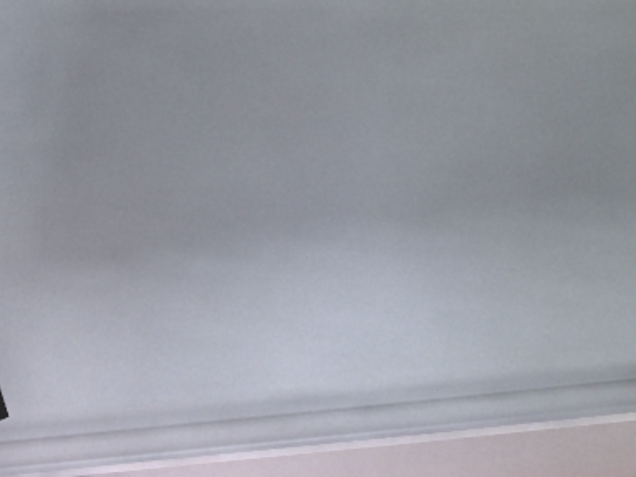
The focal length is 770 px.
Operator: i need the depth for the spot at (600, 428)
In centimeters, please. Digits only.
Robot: 19.2
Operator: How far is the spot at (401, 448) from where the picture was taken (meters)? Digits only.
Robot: 0.194
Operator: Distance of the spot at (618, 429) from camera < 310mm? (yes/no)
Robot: yes
